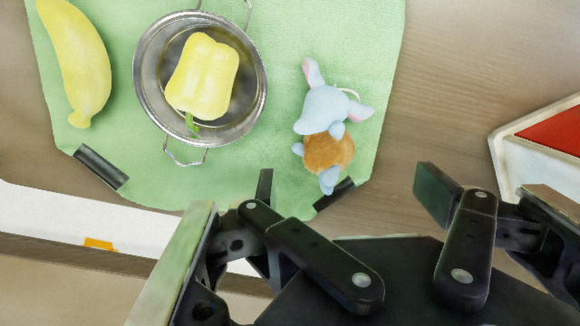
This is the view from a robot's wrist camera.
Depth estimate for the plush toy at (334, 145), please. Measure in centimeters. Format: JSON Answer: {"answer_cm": 22.2}
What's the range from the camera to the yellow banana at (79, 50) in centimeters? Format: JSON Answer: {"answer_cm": 19.7}
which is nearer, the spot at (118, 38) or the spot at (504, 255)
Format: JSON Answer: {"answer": "spot at (118, 38)"}
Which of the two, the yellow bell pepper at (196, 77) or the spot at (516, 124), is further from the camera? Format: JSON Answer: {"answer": "spot at (516, 124)"}
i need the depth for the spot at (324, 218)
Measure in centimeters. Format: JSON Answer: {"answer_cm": 30.1}
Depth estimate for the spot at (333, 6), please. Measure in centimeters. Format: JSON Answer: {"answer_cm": 21.8}
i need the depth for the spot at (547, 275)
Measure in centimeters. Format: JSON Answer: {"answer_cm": 10.2}
